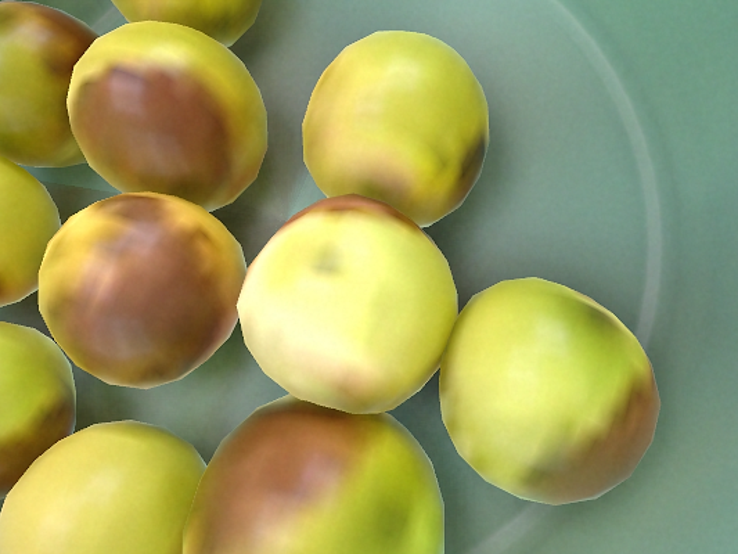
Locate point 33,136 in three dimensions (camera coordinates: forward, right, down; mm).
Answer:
(133, -83, -35)

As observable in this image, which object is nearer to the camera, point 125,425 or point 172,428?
point 125,425

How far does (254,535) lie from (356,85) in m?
0.083

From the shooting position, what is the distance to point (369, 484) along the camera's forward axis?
0.092 meters

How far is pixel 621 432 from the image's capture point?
0.087 m

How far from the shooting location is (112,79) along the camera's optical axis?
0.372ft

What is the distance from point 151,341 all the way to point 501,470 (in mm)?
71

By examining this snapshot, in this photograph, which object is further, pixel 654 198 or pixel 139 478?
pixel 654 198

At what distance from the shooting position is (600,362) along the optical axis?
87 millimetres

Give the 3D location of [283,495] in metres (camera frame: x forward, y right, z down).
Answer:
(0.089, -0.014, 0.036)

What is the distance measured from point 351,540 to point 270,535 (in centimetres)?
1.3

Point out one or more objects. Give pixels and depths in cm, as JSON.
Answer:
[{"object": "jujube", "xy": [319, 301], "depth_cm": 9.3}]

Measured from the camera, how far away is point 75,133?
122 mm

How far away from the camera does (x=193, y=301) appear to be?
109mm

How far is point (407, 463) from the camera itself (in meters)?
0.100

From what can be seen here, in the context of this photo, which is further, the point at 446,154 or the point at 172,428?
the point at 172,428

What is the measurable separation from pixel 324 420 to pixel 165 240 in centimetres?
4.8

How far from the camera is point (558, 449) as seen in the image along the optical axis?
86mm
